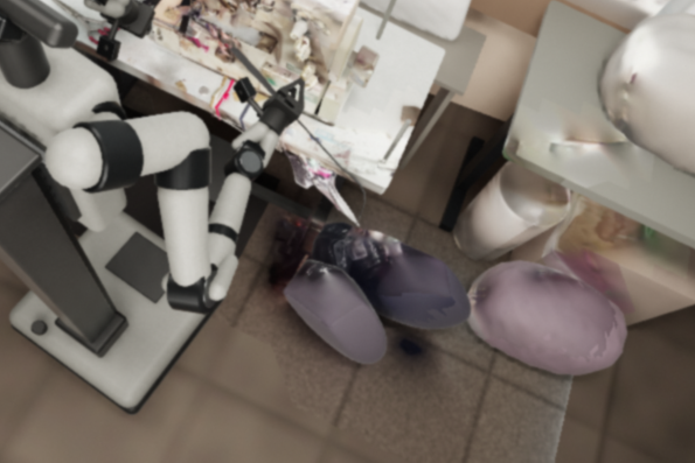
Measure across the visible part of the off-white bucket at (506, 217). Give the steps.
Actual size ≈ 23.7 cm
Edge pixels: (481, 190), (534, 236)
Apparent size = √((534 - 481)² + (236 - 190)²) = 70 px
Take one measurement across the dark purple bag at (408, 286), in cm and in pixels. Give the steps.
Actual size ≈ 55.3 cm
Edge pixels: (313, 241), (469, 315)
Apparent size = √((469 - 313)² + (315 - 241)²) = 173 px
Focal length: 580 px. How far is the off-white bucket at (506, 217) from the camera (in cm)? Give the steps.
Distance = focal length × actual size / apparent size = 580 × 23.7 / 70 = 196.4 cm
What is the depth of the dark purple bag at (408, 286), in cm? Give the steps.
Distance = focal length × actual size / apparent size = 580 × 55.3 / 173 = 185.4 cm
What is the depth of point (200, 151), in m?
0.882
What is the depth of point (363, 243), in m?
1.762
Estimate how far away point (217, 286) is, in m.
0.980
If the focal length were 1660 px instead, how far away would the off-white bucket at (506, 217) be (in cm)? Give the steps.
Distance = focal length × actual size / apparent size = 1660 × 23.7 / 70 = 562.0 cm
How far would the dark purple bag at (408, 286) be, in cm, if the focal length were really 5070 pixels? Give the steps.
Distance = focal length × actual size / apparent size = 5070 × 55.3 / 173 = 1620.6 cm
